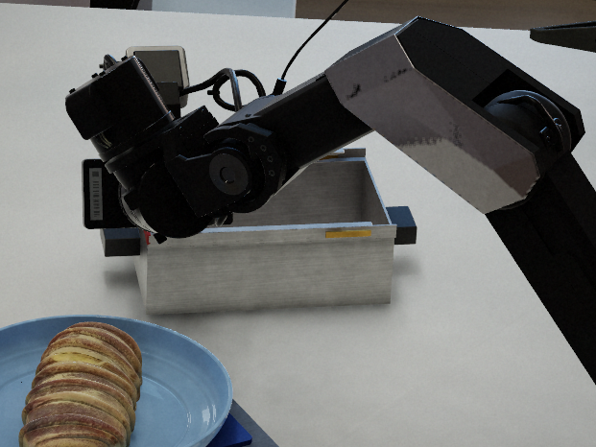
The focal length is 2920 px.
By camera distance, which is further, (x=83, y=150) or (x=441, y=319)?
(x=83, y=150)

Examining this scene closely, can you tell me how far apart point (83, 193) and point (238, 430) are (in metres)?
0.251

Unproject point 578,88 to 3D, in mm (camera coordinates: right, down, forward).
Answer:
(252, -121, 2620)

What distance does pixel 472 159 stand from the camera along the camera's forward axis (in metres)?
1.847

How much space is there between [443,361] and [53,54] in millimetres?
611

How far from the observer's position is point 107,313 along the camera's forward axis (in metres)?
2.230

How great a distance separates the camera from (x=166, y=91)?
6.758 ft

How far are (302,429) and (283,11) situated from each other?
58.84 inches

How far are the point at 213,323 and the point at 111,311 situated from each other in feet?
0.260

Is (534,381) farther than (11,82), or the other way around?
(11,82)

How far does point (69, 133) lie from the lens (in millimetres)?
2496

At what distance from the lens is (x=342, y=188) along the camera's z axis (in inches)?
92.21

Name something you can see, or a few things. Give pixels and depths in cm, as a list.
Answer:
- long bread [104, 358]: 194.6 cm

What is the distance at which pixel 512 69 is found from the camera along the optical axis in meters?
1.891

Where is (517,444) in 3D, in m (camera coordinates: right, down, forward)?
(0.157, 0.158, 2.091)

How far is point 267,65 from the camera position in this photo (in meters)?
2.634

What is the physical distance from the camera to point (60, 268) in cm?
228.9

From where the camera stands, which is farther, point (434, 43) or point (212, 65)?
point (212, 65)
